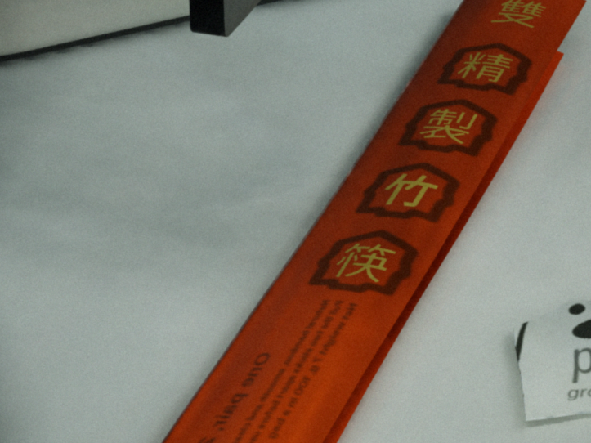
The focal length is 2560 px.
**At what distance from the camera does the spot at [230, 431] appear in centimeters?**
Close to 44.8 cm.

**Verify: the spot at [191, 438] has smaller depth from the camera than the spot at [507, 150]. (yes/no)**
yes

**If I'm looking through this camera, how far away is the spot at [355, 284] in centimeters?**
48.4 cm or so.

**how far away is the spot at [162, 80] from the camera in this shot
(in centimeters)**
Looks like 57.6 cm.

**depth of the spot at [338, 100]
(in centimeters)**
Maybe 56.6 cm.

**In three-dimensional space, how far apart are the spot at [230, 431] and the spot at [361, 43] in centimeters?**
Estimated: 16.3 cm.

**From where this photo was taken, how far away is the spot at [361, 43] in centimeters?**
It's about 58.9 cm away.

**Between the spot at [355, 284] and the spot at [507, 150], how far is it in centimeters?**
About 7.1 cm, straight-line.

